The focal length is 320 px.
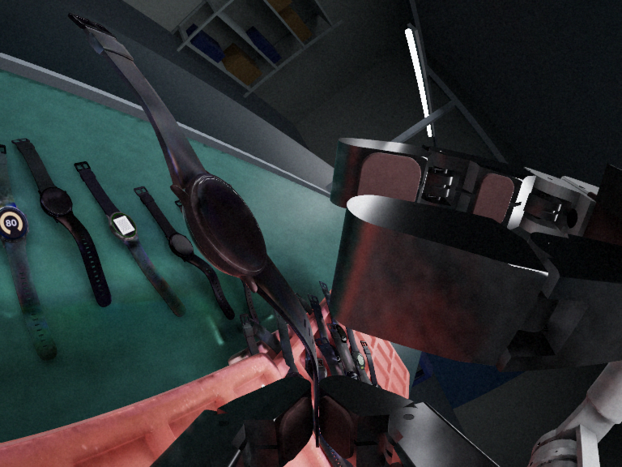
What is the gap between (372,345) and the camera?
690mm

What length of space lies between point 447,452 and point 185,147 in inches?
5.89

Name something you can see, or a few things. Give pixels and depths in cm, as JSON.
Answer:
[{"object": "dark faced watch", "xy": [227, 220], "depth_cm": 11.2}, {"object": "smartwatch", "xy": [11, 216], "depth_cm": 22.0}, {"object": "black watch", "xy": [58, 199], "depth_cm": 28.5}]

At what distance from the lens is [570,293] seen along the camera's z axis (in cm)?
6.0

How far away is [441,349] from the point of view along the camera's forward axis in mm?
78

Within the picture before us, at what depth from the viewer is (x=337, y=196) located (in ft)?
0.532

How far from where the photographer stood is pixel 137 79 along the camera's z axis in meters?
0.099

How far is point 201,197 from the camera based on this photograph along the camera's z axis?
10.3 centimetres

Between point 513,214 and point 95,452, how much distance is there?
26.6cm

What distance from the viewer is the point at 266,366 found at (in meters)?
0.269

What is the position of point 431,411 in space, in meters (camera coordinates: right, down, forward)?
(0.054, 0.079, 0.119)

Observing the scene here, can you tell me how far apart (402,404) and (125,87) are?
0.652 meters

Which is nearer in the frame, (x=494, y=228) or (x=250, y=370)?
(x=494, y=228)

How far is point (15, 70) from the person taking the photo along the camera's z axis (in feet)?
0.919

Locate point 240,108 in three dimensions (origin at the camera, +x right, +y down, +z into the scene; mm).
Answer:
(-247, -440, 1043)

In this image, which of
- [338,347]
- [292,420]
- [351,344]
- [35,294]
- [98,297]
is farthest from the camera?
[351,344]

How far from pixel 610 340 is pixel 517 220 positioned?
118mm
